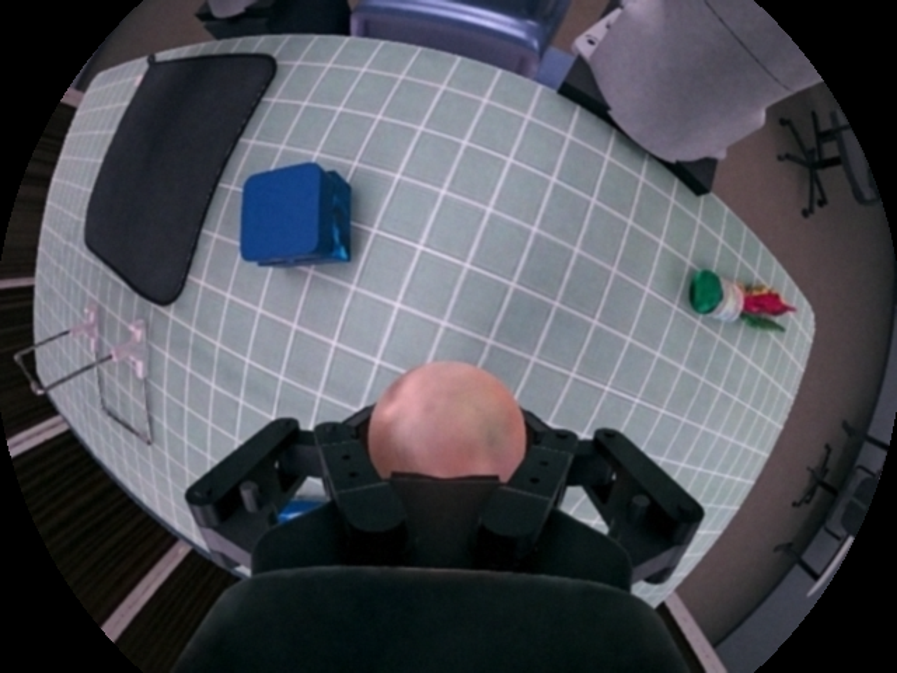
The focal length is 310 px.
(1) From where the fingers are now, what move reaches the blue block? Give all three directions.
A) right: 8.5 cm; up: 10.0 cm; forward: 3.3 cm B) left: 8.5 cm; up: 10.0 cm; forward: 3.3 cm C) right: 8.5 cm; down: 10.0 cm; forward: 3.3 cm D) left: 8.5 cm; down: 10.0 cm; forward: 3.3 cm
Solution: B
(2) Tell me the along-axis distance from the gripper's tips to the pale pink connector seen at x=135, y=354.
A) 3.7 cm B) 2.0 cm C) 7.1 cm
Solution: C
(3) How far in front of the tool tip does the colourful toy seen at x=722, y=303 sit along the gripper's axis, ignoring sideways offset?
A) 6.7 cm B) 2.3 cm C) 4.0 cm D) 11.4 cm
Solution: A
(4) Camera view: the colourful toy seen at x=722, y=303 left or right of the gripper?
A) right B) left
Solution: A
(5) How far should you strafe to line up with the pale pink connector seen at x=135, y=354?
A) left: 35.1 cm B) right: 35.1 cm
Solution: A
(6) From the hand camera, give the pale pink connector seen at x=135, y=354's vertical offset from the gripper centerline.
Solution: Up: 0.8 cm
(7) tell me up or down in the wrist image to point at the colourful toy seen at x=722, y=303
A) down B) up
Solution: B
